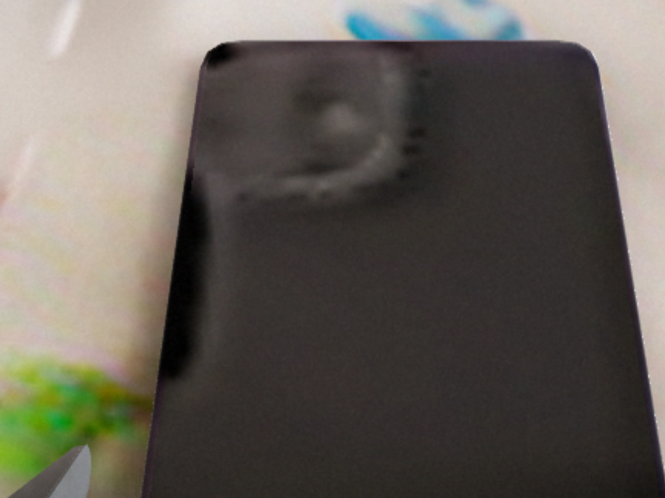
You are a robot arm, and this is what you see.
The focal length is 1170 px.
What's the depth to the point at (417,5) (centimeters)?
27.5
